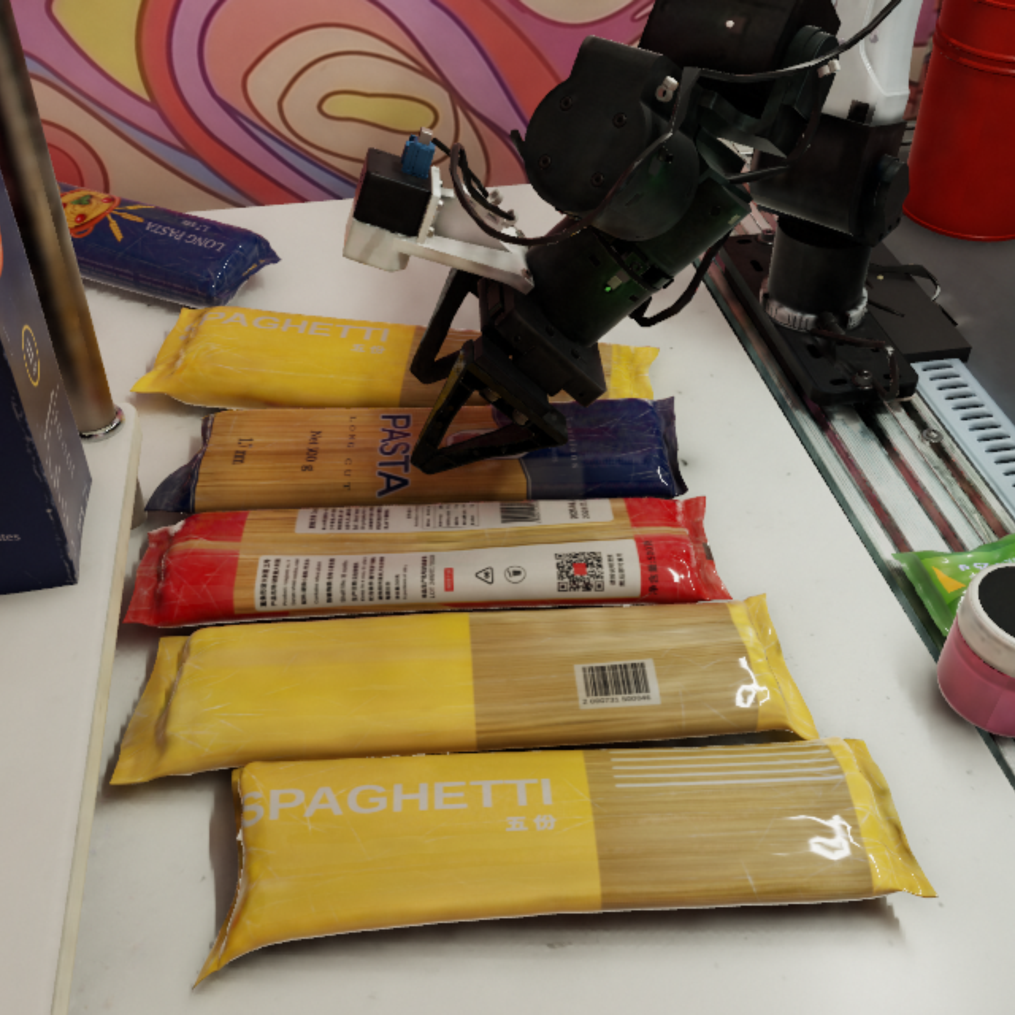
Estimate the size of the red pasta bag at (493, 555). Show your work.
Real size ≈ 28.7 cm
Edges: (136, 572), (710, 545)
Size in the image = √((710 - 136)² + (572 - 545)²) = 575 px
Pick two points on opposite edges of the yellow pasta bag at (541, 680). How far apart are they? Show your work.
Real size ≈ 29.3 cm
Edges: (136, 707), (786, 665)
Size in the image = √((786 - 136)² + (707 - 665)²) = 651 px
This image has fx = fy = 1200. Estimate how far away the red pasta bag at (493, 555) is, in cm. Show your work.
Depth = focal length · real size / size in the image = 1200 · 28.7 / 575 = 59.9 cm
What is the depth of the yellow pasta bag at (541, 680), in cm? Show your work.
Depth = focal length · real size / size in the image = 1200 · 29.3 / 651 = 54.0 cm
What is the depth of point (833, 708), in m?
0.563
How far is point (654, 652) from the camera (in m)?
0.549
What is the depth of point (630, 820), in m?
0.479
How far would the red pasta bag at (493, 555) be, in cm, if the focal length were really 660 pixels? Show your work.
Depth = focal length · real size / size in the image = 660 · 28.7 / 575 = 32.9 cm
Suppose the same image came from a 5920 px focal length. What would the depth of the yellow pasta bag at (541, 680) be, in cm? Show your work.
Depth = focal length · real size / size in the image = 5920 · 29.3 / 651 = 266.4 cm
